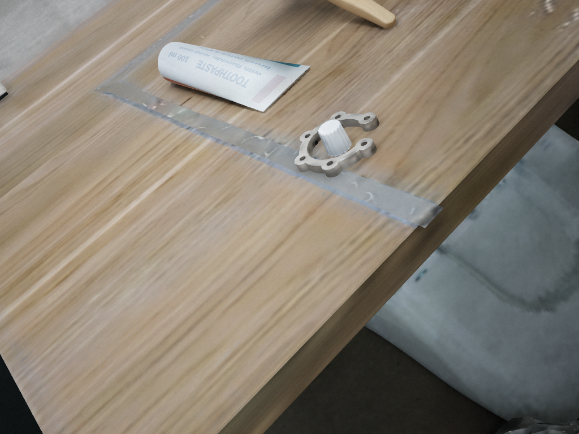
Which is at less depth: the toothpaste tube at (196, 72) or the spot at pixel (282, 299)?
the spot at pixel (282, 299)
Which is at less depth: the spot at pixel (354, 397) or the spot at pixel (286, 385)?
the spot at pixel (286, 385)
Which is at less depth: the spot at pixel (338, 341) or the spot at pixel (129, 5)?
the spot at pixel (338, 341)
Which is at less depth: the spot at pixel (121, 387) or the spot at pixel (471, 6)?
the spot at pixel (121, 387)
